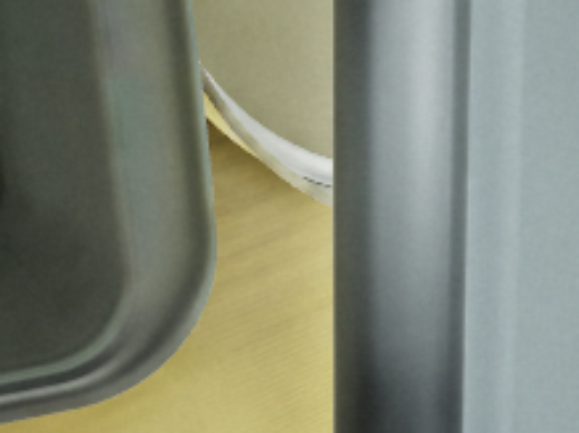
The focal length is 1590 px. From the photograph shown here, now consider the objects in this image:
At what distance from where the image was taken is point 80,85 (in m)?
0.324

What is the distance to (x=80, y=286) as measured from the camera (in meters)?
0.336

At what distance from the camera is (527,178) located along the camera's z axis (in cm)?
16.9

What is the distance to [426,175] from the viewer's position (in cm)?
10.5

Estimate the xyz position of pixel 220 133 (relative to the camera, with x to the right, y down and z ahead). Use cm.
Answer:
(-1.6, -2.0, 38.3)

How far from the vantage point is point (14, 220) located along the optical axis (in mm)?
359

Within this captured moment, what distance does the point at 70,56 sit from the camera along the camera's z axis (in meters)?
0.325

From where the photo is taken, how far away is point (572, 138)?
17.0 centimetres

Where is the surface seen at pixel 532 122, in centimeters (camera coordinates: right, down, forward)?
(2.6, -1.0, 16.8)

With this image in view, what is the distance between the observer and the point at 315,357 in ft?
1.317

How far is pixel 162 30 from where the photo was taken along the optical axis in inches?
12.43
